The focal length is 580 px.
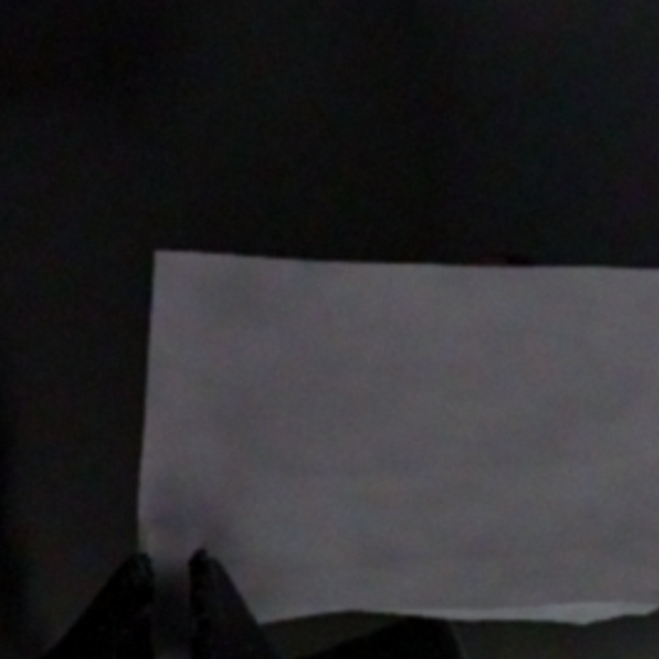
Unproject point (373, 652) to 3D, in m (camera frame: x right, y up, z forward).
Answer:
(0.020, -0.110, 0.180)

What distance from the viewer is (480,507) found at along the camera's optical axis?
0.103 m

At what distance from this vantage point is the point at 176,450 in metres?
0.090

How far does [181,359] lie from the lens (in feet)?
0.293

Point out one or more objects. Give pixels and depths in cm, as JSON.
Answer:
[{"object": "white tissue", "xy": [406, 457], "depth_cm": 9.7}]

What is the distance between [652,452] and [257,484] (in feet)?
0.257

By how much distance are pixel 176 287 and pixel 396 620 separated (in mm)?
160

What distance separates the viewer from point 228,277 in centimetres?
8.8

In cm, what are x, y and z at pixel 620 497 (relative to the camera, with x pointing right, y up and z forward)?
(6.0, -3.5, 10.7)

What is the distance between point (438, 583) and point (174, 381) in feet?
0.217

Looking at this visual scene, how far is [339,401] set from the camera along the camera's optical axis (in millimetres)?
93

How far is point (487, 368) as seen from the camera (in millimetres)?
96

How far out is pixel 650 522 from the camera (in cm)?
10.9

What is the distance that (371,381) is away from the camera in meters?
0.093

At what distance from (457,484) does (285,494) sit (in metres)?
0.030
